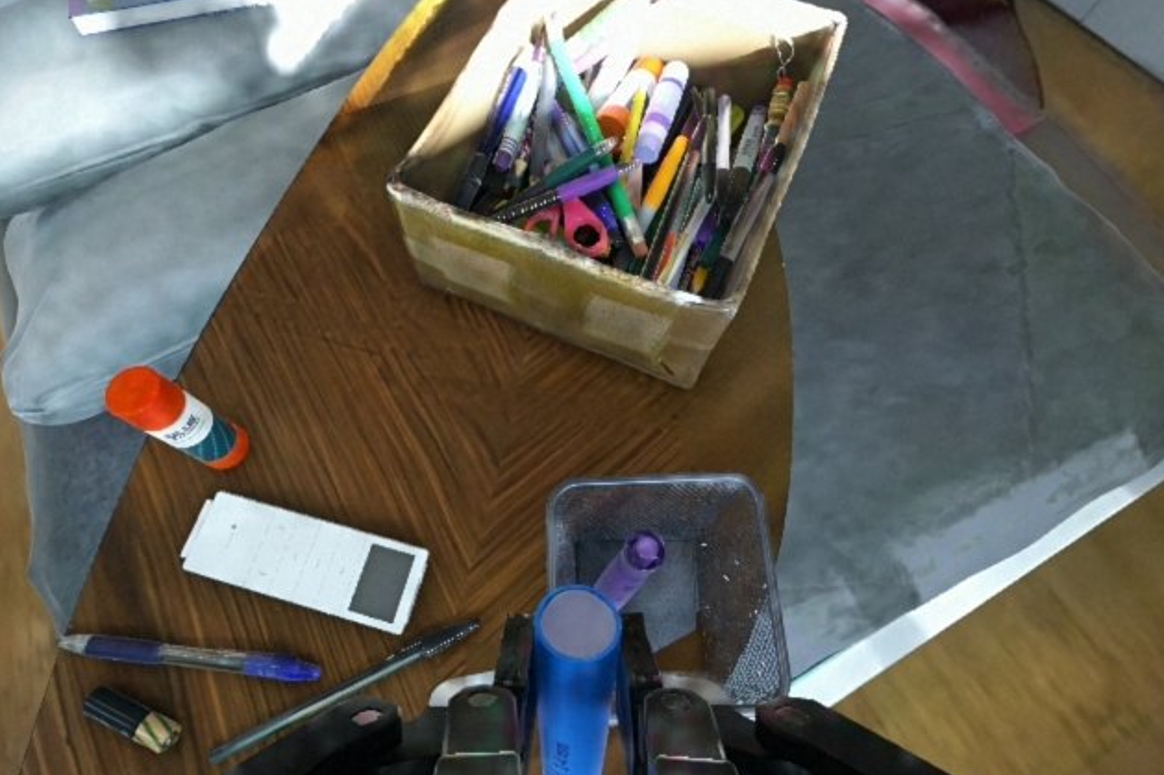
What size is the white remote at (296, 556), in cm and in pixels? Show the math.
Real size ≈ 12.9 cm
Opposite edges: (200, 527), (416, 593)
Apparent size = √((416 − 200)² + (593 − 527)²) = 226 px
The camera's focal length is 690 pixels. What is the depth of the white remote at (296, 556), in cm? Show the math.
Depth = focal length × real size ÷ apparent size = 690 × 12.9 ÷ 226 = 39.4 cm
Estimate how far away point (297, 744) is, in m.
0.11
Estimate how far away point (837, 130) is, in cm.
110.6
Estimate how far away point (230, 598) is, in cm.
38.6
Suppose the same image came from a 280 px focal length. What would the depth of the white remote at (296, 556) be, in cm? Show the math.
Depth = focal length × real size ÷ apparent size = 280 × 12.9 ÷ 226 = 16.0 cm
